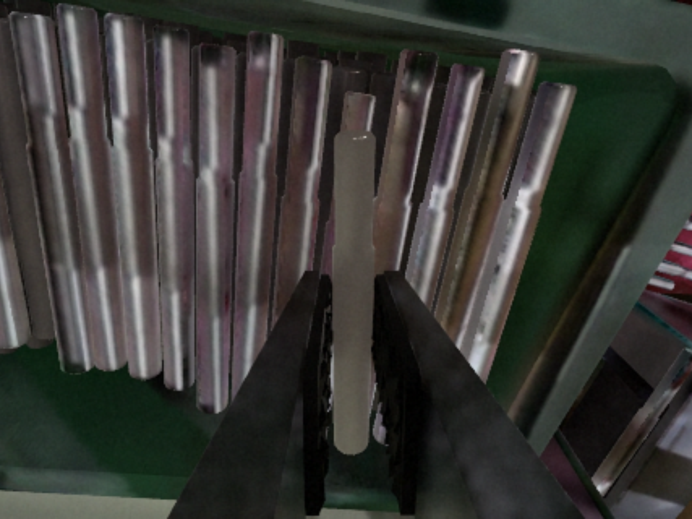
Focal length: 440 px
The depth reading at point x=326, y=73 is 121 mm.
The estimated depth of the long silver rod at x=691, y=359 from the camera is 205 mm.
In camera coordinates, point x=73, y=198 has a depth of 150 mm.
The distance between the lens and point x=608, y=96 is 149 mm.
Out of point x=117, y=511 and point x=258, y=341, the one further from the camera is point x=117, y=511.
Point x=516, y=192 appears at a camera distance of 136 mm.
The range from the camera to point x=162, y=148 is 136 mm.
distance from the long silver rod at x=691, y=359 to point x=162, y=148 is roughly 242 mm
